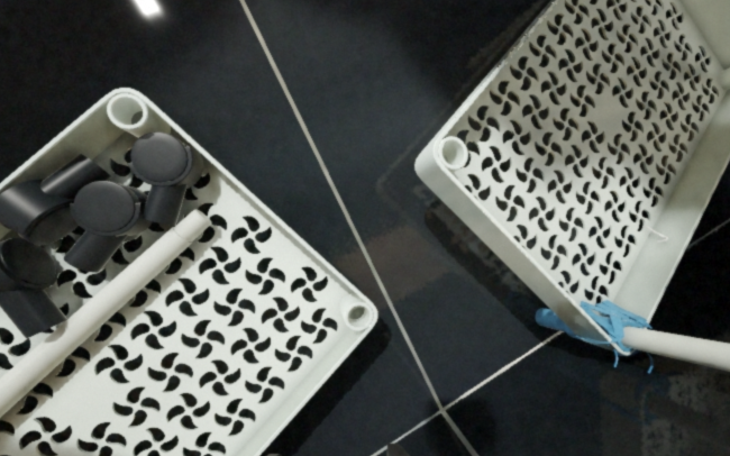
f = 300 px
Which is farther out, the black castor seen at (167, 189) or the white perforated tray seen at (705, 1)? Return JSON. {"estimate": "white perforated tray"}
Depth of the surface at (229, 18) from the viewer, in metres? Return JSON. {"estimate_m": 0.220}
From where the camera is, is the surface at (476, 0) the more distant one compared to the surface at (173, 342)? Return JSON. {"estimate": true}
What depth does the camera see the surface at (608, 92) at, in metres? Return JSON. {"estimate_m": 0.246}
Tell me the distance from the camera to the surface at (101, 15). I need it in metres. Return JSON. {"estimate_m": 0.207}
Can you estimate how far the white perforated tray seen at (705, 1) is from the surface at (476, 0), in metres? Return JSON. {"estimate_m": 0.226}
